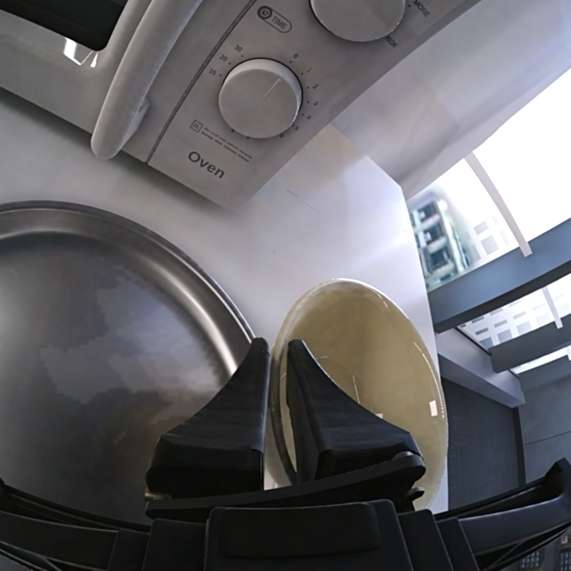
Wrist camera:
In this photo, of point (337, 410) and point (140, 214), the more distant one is point (140, 214).
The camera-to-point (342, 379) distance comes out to 19.8 centimetres.
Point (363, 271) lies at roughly 37.0 centimetres from the camera.
